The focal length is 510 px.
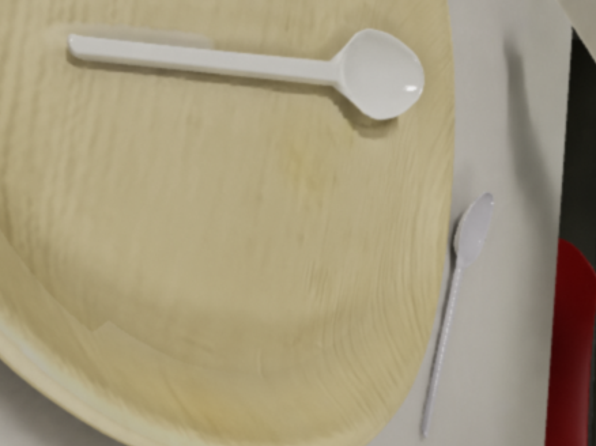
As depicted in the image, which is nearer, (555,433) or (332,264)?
(332,264)

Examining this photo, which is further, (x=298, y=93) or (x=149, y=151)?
(x=298, y=93)

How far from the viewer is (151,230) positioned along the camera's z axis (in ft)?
0.469

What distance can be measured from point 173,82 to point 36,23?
1.41 inches

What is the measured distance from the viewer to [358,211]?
0.741ft

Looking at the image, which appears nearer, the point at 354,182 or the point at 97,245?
the point at 97,245

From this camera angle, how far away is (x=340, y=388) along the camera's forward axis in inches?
7.31

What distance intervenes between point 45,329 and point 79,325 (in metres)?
0.016

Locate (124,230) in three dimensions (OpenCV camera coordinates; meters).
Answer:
(-0.043, 0.002, 0.137)

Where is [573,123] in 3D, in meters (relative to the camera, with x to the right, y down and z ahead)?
(1.050, -0.383, 1.837)

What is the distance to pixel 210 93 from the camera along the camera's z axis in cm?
16.1

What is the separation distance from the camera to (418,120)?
0.270 metres

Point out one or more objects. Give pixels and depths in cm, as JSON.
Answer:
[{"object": "white spoon", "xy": [369, 56], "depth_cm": 22.8}]

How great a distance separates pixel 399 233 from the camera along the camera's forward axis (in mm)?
255

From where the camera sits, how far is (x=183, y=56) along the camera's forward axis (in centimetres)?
14.8

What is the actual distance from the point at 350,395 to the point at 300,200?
0.074 m

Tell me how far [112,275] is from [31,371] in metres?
0.041

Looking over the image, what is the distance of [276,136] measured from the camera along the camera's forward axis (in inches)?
7.26
